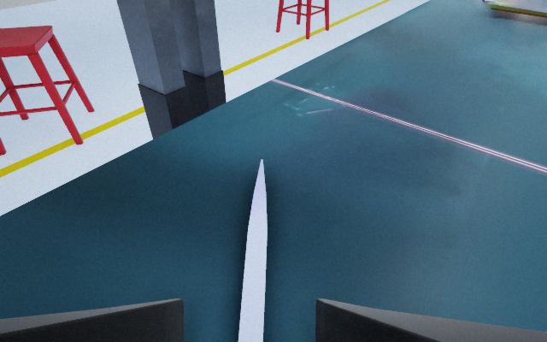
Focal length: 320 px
Approach-axis distance from fingertips to the pointed strip at pixel column 253, row 299, please. (in inches) A rough figure will do. Write numbers in words.
one inch
How far is pixel column 117, row 303 laterally from where the fingertips are (inches)? A rough figure will do. Write numbers in words.
left two inches
What distance is pixel column 117, row 303 from the camera at (inches)? A rough figure will do. Write numbers in words.
five inches
Q: lateral offset of pixel column 511, row 138 from the end effector's fingertips. (in inches) A rough figure will do. Write numbers in words.
right six inches
Question for the scene: gripper goes 4.2 inches ahead in its facing direction — is pixel column 255, row 115 still beyond it?
yes
Depth to pixel column 511, row 138, please. (in inches) A rough figure will do. Write numbers in words.
eight inches
